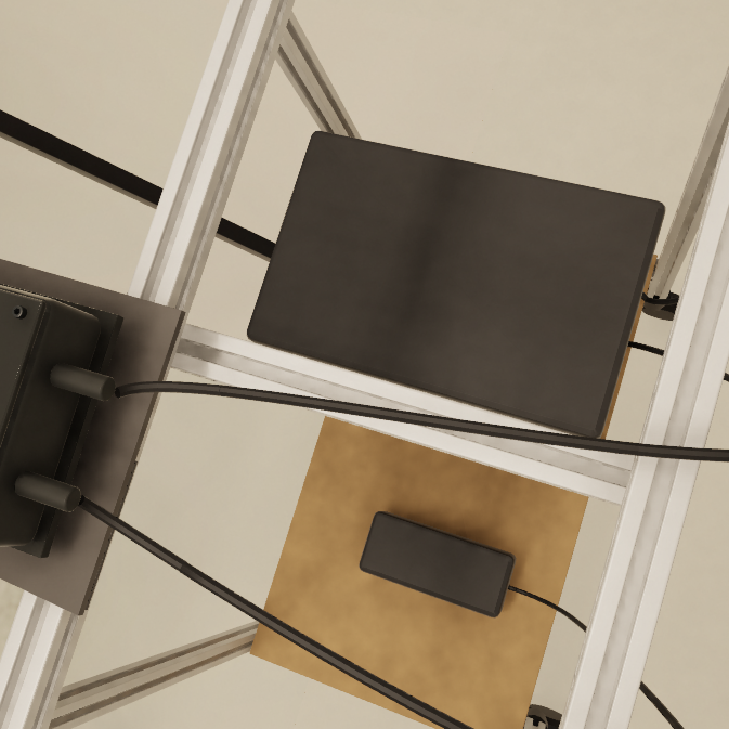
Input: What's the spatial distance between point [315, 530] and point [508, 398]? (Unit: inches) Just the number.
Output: 15.0
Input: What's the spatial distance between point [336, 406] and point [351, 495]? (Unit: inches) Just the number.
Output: 22.8
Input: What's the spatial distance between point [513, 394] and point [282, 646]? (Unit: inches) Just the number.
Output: 17.5
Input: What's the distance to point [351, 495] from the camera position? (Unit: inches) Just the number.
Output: 33.7
